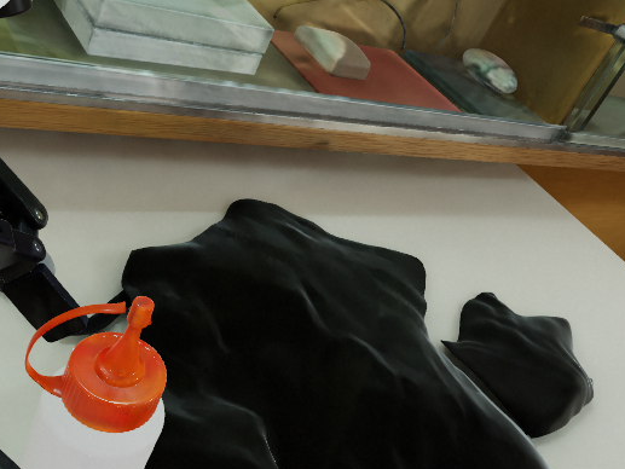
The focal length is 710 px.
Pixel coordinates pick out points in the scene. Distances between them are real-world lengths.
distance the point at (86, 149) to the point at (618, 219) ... 161.2cm
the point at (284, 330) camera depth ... 56.7cm
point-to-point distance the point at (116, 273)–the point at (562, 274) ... 60.6cm
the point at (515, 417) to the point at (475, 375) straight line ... 6.0cm
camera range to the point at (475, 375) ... 69.4cm
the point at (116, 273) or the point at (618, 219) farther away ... the point at (618, 219)
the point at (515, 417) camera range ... 64.8cm
